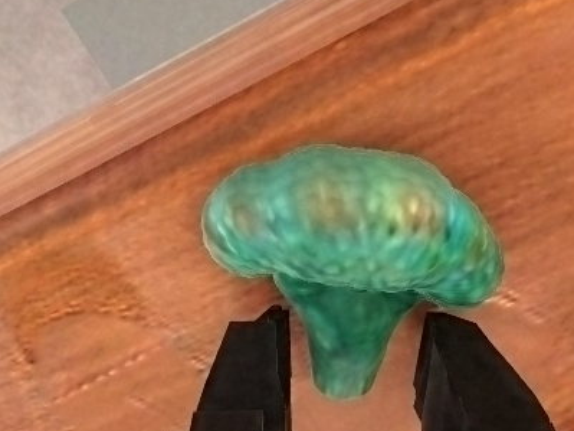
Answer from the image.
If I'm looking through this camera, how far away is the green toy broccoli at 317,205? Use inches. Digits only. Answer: 4.7
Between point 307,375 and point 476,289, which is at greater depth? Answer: point 307,375
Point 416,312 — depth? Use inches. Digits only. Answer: 6.5
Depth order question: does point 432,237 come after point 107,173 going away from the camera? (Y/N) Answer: N
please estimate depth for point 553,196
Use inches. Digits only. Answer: 5.9
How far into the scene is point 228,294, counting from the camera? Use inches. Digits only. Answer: 6.6
